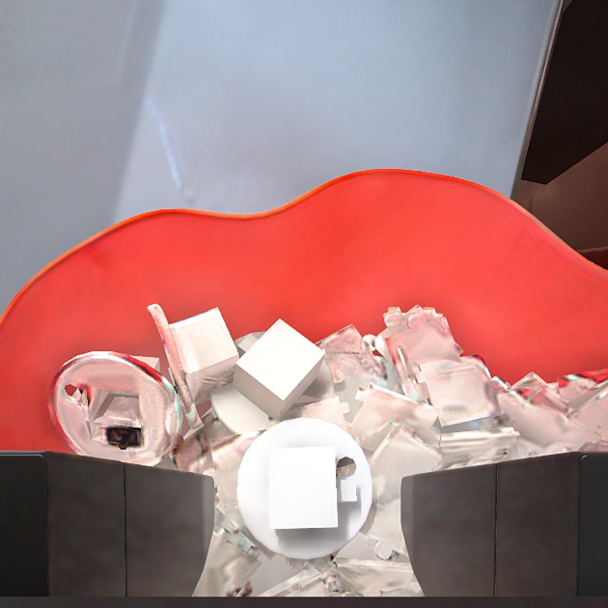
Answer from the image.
The depth of the round housing @ column 300, row 483 is 142 millimetres.
The depth of the point at column 141, row 392 is 153 millimetres.
The depth of the point at column 590, row 553 is 66 millimetres.
The depth of the point at column 271, row 255 is 152 millimetres.
The depth of the point at column 378, row 531 is 160 millimetres.
The depth of the point at column 412, row 179 is 153 millimetres.
From where the picture was taken, the point at column 89, row 355 is about 149 millimetres away.
